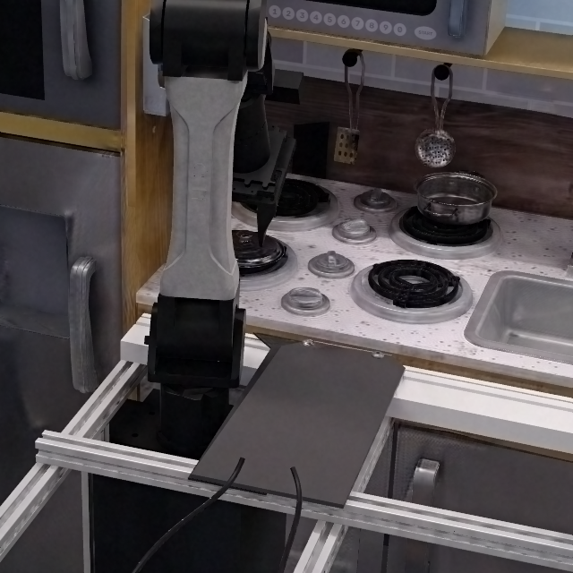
[INFO] the spot at (226, 354) observed depth: 1.3 m
[INFO] the silver metal pot seen at (451, 197) observed depth: 1.8 m
[INFO] the hanging slotted turner seen at (345, 159) camera depth: 1.8 m
